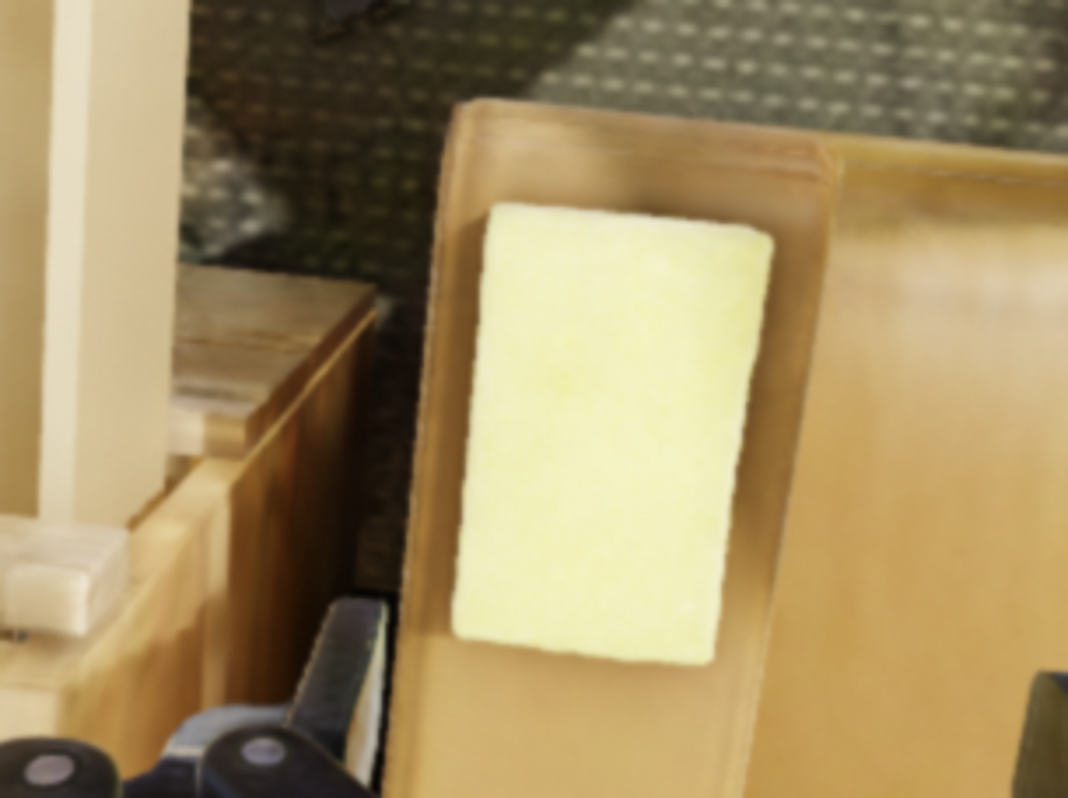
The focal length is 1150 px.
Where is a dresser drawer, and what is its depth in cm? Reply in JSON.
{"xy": [288, 327], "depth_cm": 69.4}
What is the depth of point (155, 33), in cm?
40.8
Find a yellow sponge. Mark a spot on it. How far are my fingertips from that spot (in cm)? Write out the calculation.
Where the fingertips would meet: pixel (686, 655), depth ≈ 16.7 cm
Yellow sponge: pixel (618, 372), depth ≈ 28.4 cm
Ahead = object depth − fingertip depth = 28.4 − 16.7 = 11.7 cm
Right of the fingertips ≈ 0.4 cm
Down from the fingertips ≈ -3.8 cm
Distance = √(ahead² + right² + down²) = √(11.7² + 0.4² + (-3.8)²) = 12.3 cm
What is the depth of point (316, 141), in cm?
98.6
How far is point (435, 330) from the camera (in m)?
0.31
